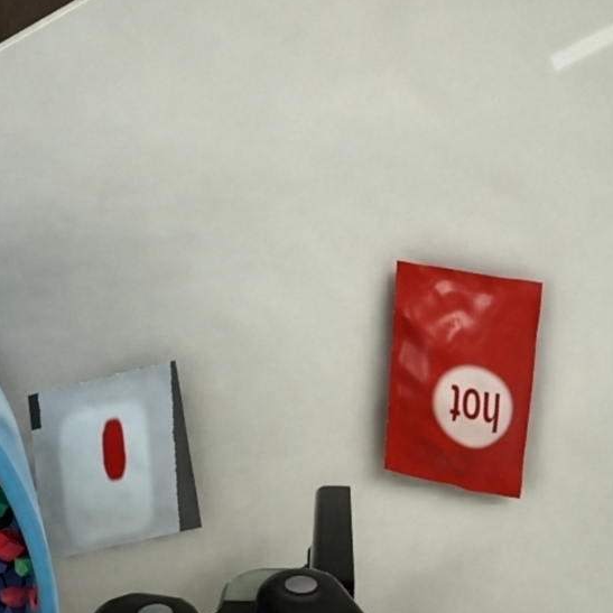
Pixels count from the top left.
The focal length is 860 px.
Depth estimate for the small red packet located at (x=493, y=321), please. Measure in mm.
219
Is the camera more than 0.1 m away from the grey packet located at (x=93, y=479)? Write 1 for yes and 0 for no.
1
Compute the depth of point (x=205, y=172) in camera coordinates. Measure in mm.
219
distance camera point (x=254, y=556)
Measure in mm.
254
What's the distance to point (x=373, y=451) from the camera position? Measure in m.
0.241
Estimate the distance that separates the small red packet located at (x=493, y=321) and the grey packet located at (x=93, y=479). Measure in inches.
4.7
